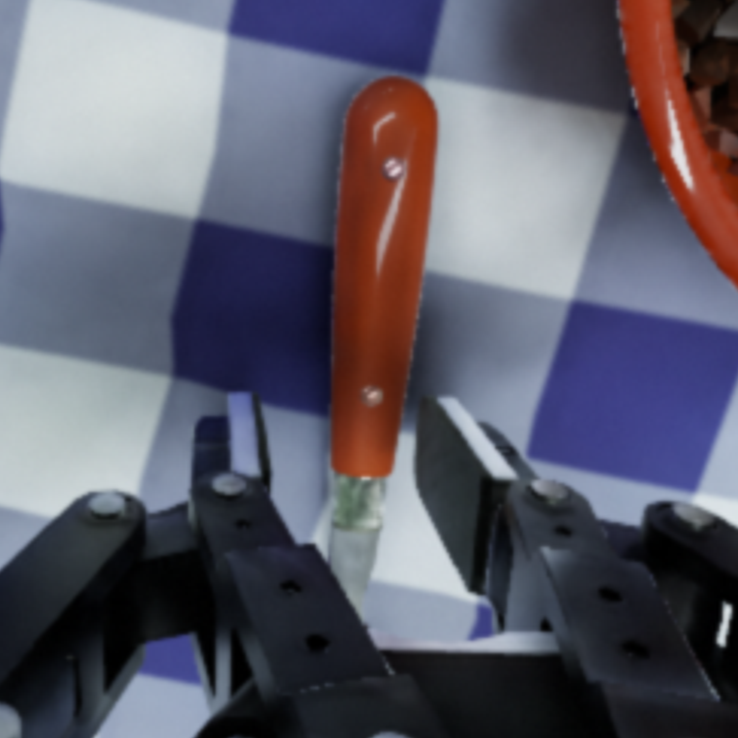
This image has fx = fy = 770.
Checking: how far is pixel 56,208 from my camera right now? Use inches. Tell me briefly. Depth: 6.3 in.
Which is closer to where the photo was taken from, pixel 654,205 or the red handled utensil at 408,165? Answer in a sentence. The closer one is the red handled utensil at 408,165.
What's the 3D distance the red handled utensil at 408,165 to pixel 56,208? Use inches. Tell me briefly. roughly 3.0 in
What's the z-distance of pixel 414,700 from the camera? Use inches. Tell me briefly. Close to 3.0 in.
Calculate the distance from pixel 384,217 to pixel 356,287. Use inches. Answer in a sentence. That's roughly 0.6 in.
In this picture, how far from the camera is pixel 68,159? Use inches. Tell me briefly. Around 6.1 in.
Measure how far pixel 68,159 and pixel 414,700 are from each other. Use inches. Answer in a sentence. That's roughly 5.1 in.
